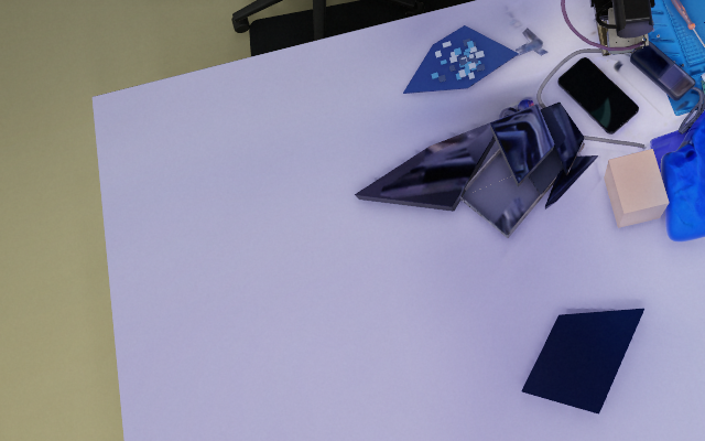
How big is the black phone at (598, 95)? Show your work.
True size ≈ 15.0 cm
Opposite edges: (570, 67), (626, 123)
Size in the image = √((626 - 570)² + (123 - 67)²) = 79 px
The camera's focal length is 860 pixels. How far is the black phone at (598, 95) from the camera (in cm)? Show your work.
Depth = focal length × true size / size in the image = 860 × 15.0 / 79 = 163.3 cm
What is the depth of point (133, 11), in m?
2.760
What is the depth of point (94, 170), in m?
2.673
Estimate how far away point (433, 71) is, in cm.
170.6
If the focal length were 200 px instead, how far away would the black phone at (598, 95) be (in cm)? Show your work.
Depth = focal length × true size / size in the image = 200 × 15.0 / 79 = 38.0 cm
